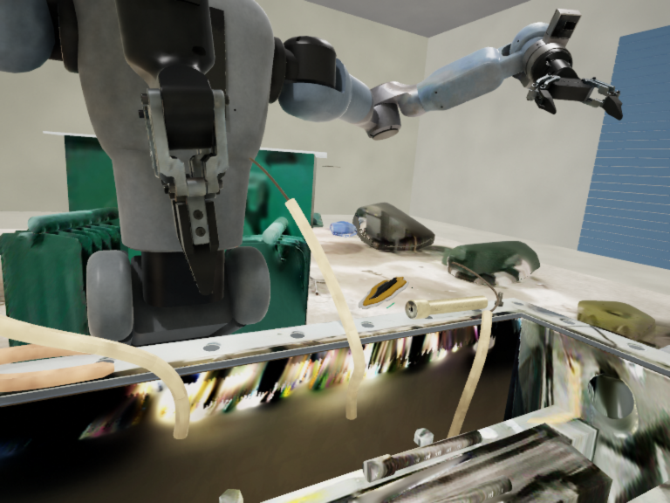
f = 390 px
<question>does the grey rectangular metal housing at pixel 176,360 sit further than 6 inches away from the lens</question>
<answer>yes</answer>
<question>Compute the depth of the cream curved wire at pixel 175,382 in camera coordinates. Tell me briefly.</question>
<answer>Along the camera's viewing axis, the cream curved wire at pixel 175,382 is 11 inches out.</answer>
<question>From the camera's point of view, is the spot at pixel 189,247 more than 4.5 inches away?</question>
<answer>yes</answer>
